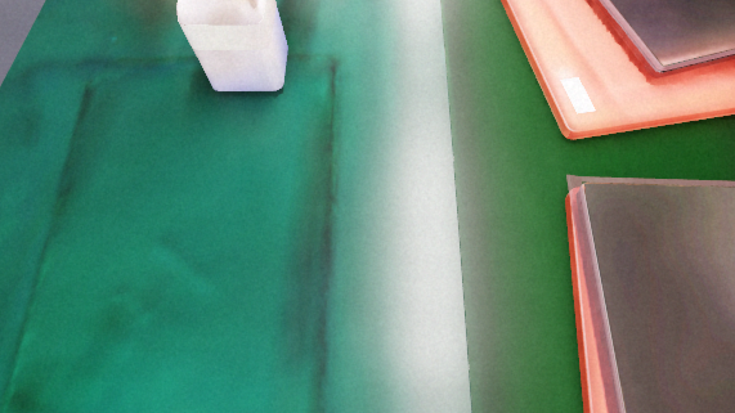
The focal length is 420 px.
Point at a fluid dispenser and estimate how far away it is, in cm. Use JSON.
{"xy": [234, 27], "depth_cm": 32.7}
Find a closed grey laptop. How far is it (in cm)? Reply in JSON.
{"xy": [734, 5], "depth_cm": 41.7}
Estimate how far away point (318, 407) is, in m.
0.28
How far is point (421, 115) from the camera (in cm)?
38.4
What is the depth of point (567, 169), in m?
0.37
